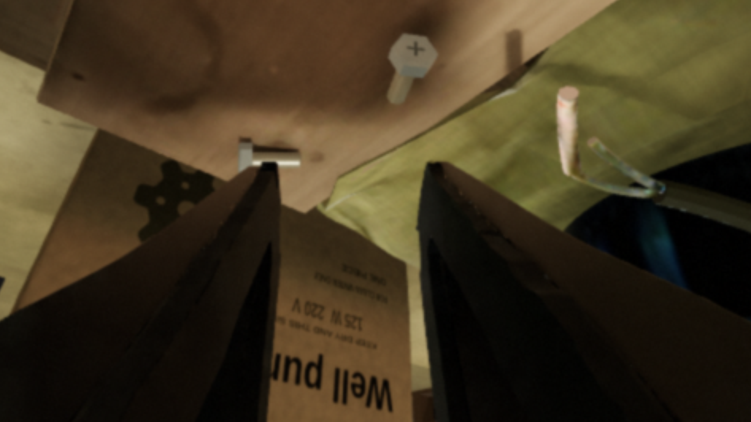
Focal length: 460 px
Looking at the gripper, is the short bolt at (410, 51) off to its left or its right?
Looks like right.
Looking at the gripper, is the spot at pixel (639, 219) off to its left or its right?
Looks like right.
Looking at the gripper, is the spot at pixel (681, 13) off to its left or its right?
Looks like right.
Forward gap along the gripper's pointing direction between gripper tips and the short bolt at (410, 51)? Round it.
The short bolt at (410, 51): 4 centimeters.
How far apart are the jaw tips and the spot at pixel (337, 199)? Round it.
The fingertips are 8 centimeters from the spot at pixel (337, 199).
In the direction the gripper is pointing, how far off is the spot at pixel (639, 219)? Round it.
About 3 centimeters, forward only.
